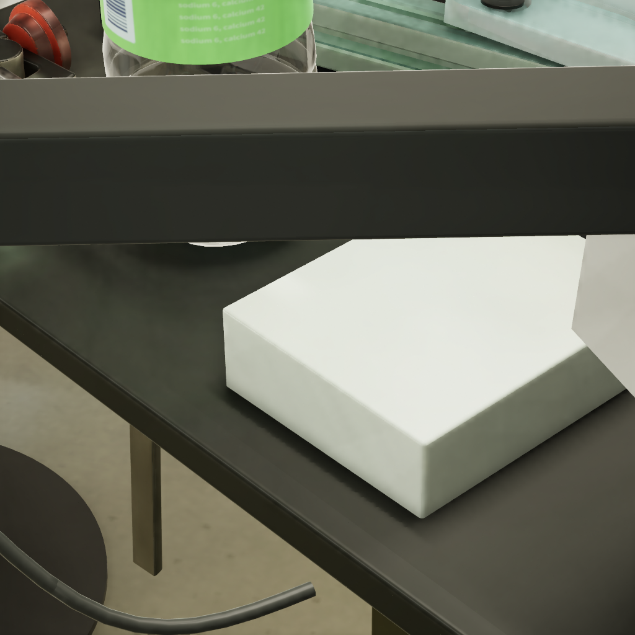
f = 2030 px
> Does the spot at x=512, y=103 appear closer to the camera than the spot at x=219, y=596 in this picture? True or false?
True.
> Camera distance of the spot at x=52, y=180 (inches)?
14.4 inches.
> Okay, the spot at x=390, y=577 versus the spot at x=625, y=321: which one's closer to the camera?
The spot at x=625, y=321.
